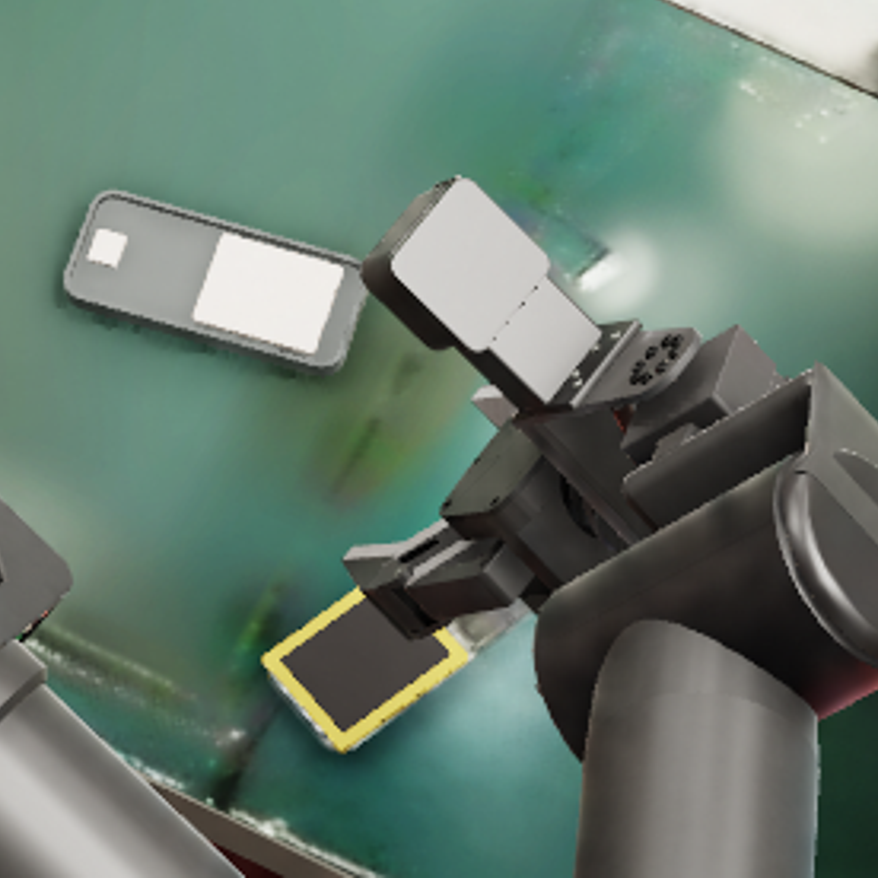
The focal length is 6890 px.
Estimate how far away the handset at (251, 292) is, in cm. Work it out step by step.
Real span ≈ 11.4 cm
Endpoints: (76, 243), (355, 322)
Apparent span = √((355 − 76)² + (322 − 243)²) = 290 px
Depth = focal length × real span / apparent span = 6890 × 11.4 / 290 = 270.8 cm
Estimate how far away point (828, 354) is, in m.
2.705
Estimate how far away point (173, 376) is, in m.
2.685
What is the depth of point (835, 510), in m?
2.176
